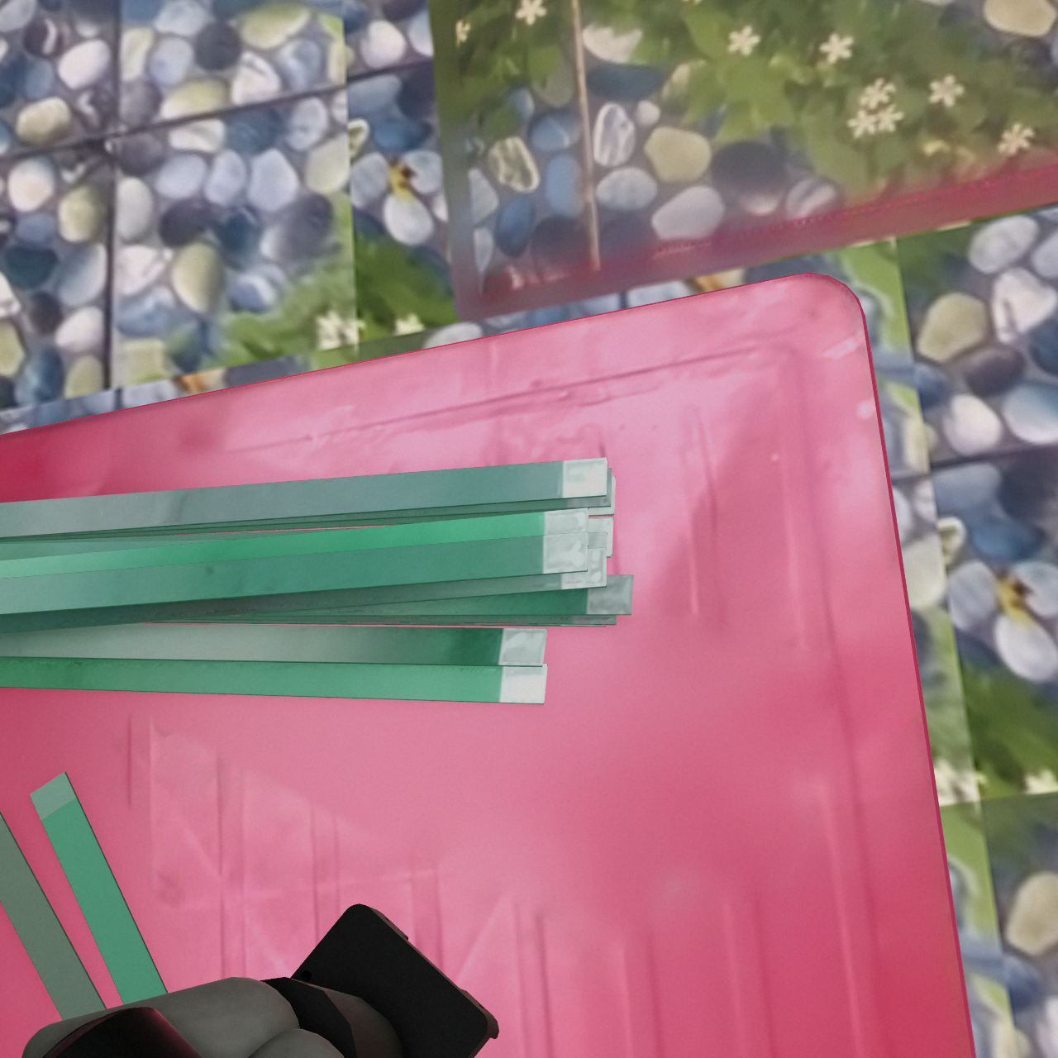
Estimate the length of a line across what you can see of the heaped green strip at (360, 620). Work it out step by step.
Actual size ≈ 17.2 cm
Edges: (219, 620), (616, 620)
Size in the image = 616 - 219 = 397 px
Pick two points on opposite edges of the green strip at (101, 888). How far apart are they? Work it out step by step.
Actual size ≈ 1.9 cm
Edges: (77, 900), (117, 882)
Size in the image = √((117 - 77)² + (900 - 882)²) = 44 px
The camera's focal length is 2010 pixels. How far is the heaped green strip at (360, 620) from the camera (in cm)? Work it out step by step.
Depth = focal length · actual size / size in the image = 2010 · 17.2 / 397 = 87.1 cm
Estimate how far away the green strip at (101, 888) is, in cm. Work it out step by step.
Depth = focal length · actual size / size in the image = 2010 · 1.9 / 44 = 86.8 cm
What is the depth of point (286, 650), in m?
0.837
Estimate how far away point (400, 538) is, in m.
0.833
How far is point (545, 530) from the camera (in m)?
0.816
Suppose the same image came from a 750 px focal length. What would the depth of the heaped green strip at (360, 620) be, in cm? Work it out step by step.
Depth = focal length · actual size / size in the image = 750 · 17.2 / 397 = 32.5 cm
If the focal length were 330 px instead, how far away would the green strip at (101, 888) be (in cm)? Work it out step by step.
Depth = focal length · actual size / size in the image = 330 · 1.9 / 44 = 14.2 cm
